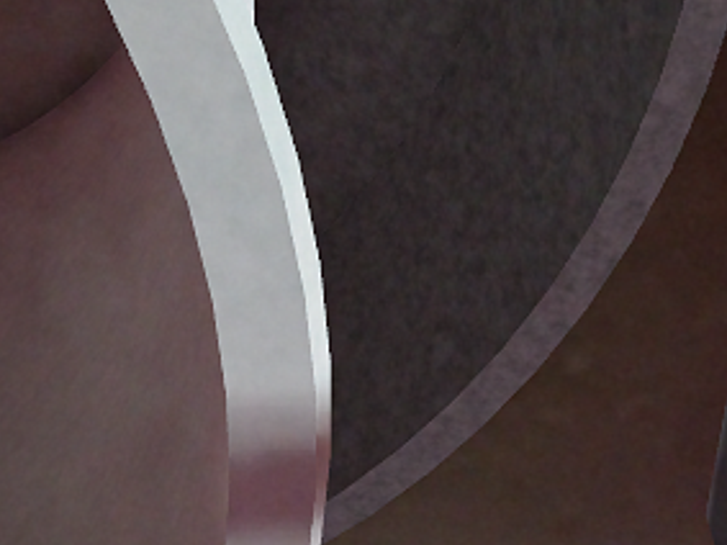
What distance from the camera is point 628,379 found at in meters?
0.38

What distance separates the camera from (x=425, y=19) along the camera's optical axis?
0.32m

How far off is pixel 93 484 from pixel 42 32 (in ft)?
0.41

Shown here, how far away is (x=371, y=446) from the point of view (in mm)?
320

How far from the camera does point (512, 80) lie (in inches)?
12.16

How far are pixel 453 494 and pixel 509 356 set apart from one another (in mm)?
101

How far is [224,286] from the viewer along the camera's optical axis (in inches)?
5.60

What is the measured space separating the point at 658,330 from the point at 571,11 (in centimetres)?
10.0

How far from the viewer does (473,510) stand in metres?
0.40

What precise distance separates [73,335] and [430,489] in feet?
0.47

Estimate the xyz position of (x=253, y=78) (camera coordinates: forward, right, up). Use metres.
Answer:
(0.134, -0.008, 0.014)

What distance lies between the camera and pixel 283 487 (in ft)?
0.50

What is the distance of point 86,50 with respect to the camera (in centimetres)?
33.8

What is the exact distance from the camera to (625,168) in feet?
0.94

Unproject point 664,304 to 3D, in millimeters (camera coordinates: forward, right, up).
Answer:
(375, 58, -6)

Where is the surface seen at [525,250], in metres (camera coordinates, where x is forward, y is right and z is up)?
(0.304, 0.026, 0.003)
